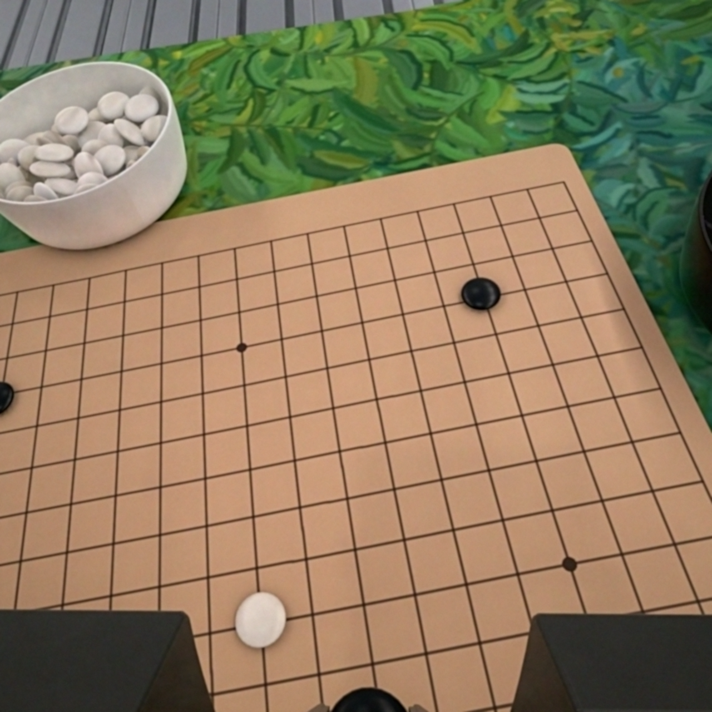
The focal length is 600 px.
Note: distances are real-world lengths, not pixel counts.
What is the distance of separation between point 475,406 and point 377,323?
7.1 cm

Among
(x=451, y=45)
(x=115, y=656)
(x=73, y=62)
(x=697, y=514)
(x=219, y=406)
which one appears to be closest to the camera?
(x=115, y=656)

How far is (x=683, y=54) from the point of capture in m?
0.412

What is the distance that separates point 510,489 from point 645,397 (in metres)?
0.082

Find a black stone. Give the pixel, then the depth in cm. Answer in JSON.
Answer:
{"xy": [490, 294], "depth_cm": 32.3}

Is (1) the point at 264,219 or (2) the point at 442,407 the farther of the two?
(1) the point at 264,219

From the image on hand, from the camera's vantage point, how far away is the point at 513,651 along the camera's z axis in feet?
0.798

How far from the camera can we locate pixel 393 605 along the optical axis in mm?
256

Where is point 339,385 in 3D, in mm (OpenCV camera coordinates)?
(-9, 15, 311)

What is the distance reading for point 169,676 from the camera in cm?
4.3

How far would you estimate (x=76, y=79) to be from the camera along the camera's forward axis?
0.403m

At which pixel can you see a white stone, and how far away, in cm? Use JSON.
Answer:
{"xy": [268, 612], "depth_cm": 25.5}

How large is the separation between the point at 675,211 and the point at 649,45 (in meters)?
0.155

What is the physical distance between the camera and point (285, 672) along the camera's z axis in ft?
0.813

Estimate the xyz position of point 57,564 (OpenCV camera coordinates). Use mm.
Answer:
(-140, 98, 280)

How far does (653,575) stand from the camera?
251mm

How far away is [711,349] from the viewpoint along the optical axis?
302 millimetres

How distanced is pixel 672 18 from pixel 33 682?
53.6cm

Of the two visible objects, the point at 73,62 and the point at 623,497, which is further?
the point at 73,62
